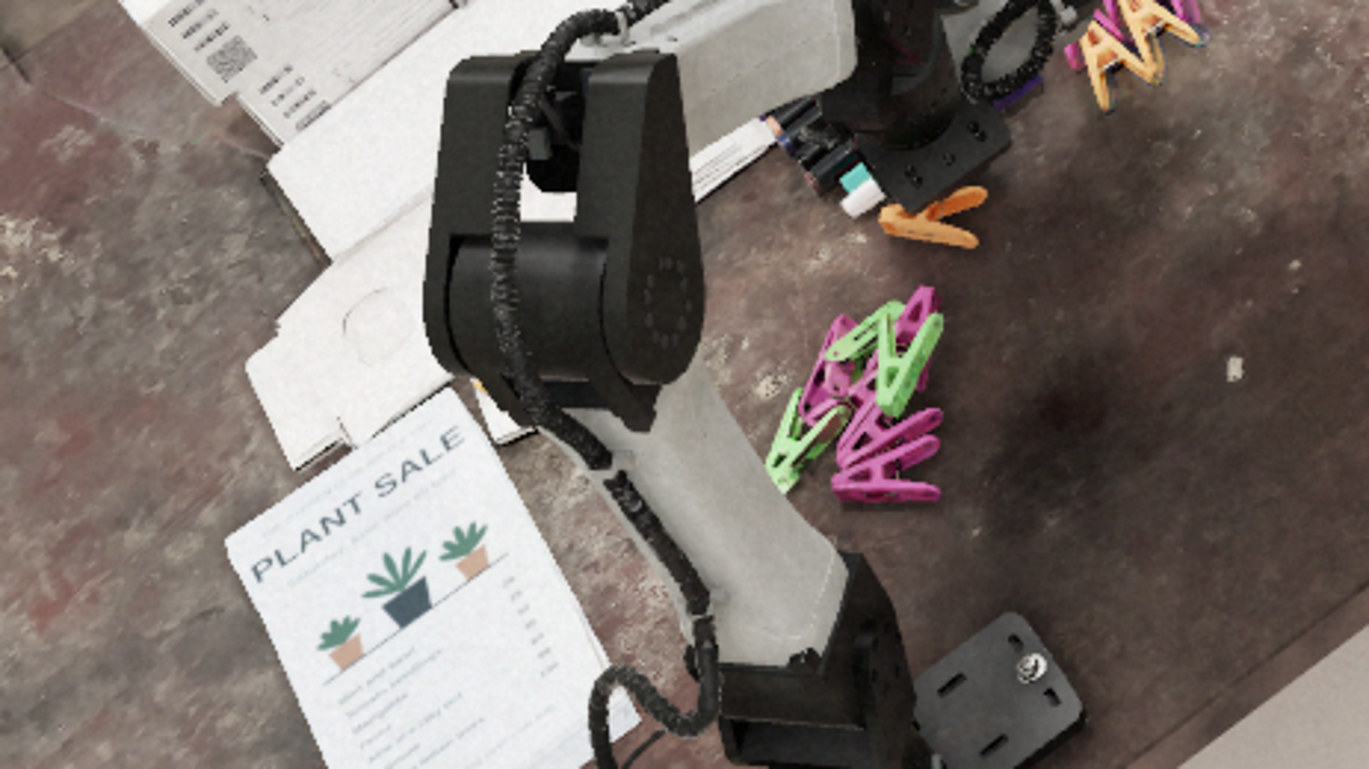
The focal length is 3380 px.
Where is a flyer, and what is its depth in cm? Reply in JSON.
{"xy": [474, 652], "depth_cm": 169.2}
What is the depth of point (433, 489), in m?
1.761
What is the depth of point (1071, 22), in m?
1.659
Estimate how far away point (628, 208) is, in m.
1.275
